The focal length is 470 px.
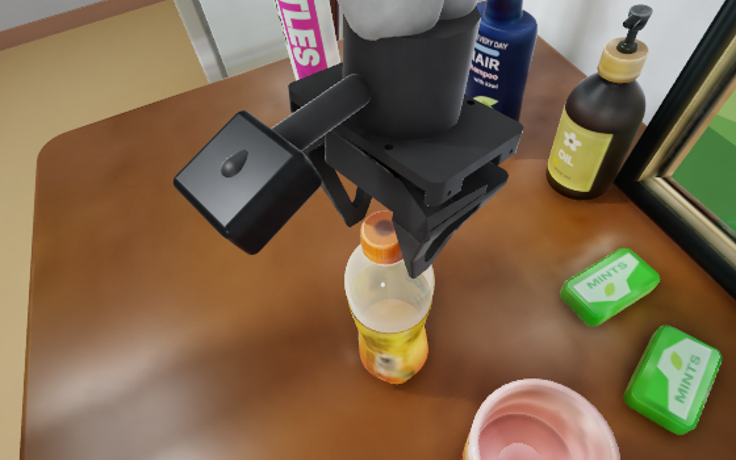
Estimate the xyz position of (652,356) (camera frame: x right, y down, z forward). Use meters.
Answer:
(0.250, 0.112, 0.415)

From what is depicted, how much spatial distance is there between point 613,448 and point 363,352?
0.198 metres

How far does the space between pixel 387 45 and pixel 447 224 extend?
8.2 centimetres

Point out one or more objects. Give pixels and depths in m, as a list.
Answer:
- brown pump bottle [582, 154]: 0.492 m
- drink bottle [387, 327]: 0.334 m
- small green box [632, 280]: 0.458 m

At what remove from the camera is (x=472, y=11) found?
0.196 meters

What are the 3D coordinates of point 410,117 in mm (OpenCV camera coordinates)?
(18, -48, 199)

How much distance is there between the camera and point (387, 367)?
1.317ft

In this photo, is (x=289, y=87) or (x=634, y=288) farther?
(x=634, y=288)

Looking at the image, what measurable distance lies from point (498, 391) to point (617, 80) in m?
0.304

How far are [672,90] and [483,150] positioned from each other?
361 mm

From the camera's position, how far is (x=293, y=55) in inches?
25.01

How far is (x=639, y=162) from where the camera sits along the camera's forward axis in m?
0.512

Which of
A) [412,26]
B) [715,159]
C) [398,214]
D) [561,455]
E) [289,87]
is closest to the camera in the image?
[412,26]

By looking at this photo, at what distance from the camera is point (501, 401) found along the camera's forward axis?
1.161 ft

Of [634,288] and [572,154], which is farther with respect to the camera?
[572,154]

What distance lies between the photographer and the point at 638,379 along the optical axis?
0.405m

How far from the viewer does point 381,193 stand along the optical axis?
21.7 centimetres

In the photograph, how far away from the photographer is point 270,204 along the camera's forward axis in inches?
6.62
